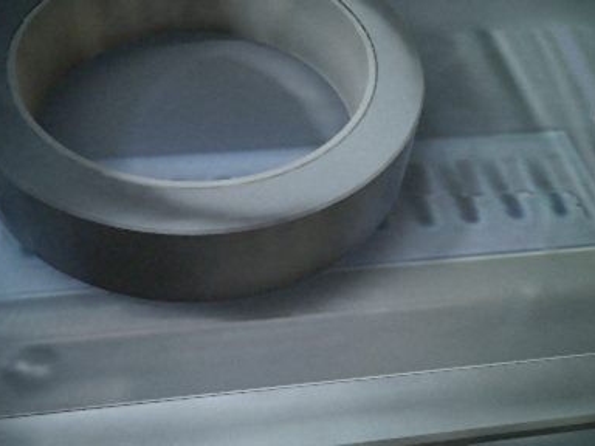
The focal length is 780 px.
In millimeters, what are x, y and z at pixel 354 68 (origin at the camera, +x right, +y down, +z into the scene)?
(14, -38, 191)

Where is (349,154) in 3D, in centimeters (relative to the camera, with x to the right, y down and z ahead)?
(1.0, -1.4, 15.7)

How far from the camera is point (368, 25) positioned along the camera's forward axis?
0.609ft

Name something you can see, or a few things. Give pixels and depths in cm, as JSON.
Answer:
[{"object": "grey tape roll", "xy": [206, 233], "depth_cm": 14.2}]

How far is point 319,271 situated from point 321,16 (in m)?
0.070

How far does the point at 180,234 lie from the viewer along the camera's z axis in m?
0.141

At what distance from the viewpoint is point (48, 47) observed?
0.617 feet

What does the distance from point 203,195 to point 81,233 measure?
2.4 centimetres

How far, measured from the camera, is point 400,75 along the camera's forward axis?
175 millimetres

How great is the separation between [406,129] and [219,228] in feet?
0.156

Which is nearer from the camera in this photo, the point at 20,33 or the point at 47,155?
the point at 47,155

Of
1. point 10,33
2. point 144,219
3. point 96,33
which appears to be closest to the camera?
point 144,219

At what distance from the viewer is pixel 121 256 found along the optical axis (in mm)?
148

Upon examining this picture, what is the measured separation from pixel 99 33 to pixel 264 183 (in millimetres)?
81

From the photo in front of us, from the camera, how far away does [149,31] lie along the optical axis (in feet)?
0.697

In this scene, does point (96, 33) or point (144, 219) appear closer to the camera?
point (144, 219)

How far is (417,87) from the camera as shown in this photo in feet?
0.565

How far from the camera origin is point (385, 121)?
16.4cm
